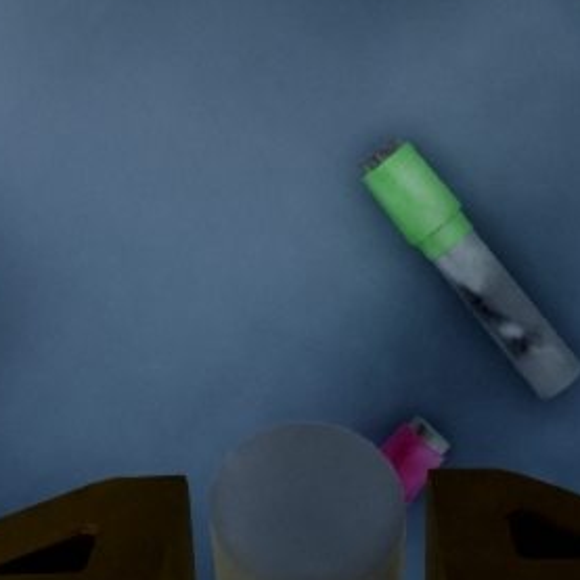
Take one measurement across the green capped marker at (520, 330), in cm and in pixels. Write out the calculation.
Actual size ≈ 5.7 cm
Edge pixels: (454, 247), (565, 387)
Apparent size = √((565 - 454)² + (387 - 247)²) = 179 px
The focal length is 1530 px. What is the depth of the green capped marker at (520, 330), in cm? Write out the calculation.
Distance = focal length × actual size / apparent size = 1530 × 5.7 / 179 = 48.7 cm
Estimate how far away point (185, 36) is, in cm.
49.7
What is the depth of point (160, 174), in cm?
49.6
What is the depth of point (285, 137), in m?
0.498
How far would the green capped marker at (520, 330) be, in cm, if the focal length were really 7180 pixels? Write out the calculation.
Distance = focal length × actual size / apparent size = 7180 × 5.7 / 179 = 228.6 cm
